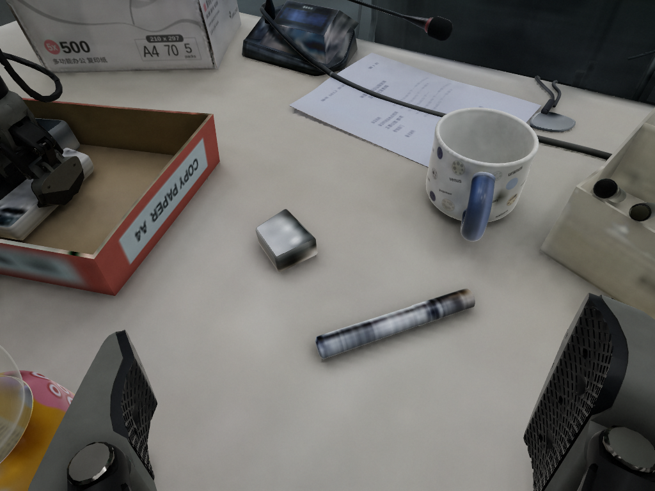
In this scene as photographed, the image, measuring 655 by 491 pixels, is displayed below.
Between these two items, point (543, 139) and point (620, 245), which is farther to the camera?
point (543, 139)

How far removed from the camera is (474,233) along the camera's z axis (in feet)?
1.169

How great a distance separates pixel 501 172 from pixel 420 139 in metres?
0.187

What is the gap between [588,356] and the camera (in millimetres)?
87

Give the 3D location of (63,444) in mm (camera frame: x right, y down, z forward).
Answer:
(-57, 43, 85)

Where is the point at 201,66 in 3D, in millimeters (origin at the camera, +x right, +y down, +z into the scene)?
(-226, -321, 707)

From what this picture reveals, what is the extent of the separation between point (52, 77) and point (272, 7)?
1.478 ft

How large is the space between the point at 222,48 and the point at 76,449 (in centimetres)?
78.8

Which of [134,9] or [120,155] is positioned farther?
[134,9]

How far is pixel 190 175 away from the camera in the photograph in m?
0.455

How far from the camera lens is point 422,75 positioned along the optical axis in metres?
0.634

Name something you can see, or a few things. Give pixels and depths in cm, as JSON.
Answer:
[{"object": "black pen", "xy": [642, 210], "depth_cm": 30.1}, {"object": "white paper sheet", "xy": [412, 135], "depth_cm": 53.2}, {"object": "white mug", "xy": [460, 173], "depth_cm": 37.4}, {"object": "black marker", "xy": [611, 190], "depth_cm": 32.1}, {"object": "small rounded block", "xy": [288, 245], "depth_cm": 38.2}, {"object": "grey rounded disc", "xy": [556, 120], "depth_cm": 53.7}]

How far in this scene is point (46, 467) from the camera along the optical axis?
0.082 m

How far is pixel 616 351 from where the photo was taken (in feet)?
0.250

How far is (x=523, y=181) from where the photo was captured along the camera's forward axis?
38.4cm

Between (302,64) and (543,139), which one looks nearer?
(543,139)

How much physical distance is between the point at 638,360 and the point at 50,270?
43.6 cm

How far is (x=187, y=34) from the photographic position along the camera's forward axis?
2.192ft
